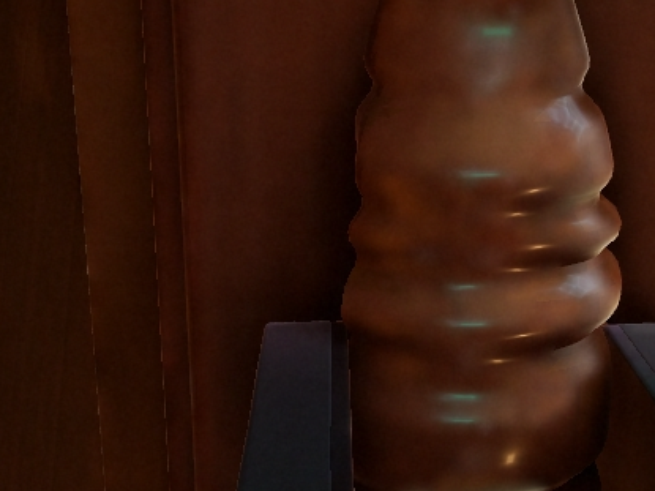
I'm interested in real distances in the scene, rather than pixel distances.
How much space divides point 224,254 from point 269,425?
2.8 cm

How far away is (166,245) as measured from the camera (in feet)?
0.322

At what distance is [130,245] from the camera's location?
0.101 meters

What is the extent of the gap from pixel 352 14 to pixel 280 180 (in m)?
0.016

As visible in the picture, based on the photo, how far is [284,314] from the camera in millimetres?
94

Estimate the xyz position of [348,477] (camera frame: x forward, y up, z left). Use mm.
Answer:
(62, -14, -1)

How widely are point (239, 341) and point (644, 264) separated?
0.038 metres

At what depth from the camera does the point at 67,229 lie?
5.47 inches

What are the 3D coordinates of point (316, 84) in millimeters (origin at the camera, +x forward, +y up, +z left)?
(88, 14, 1)

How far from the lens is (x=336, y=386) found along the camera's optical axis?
7.4cm

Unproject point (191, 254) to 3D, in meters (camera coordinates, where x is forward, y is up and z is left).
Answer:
(0.094, -0.001, 0.013)

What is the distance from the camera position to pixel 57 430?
5.44 inches

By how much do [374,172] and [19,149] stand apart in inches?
2.40

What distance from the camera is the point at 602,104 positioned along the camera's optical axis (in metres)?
0.084

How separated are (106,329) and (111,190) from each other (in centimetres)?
1.5

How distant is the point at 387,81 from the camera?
0.083m

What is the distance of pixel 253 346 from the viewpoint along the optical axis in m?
0.095

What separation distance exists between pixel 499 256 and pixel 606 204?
12 mm
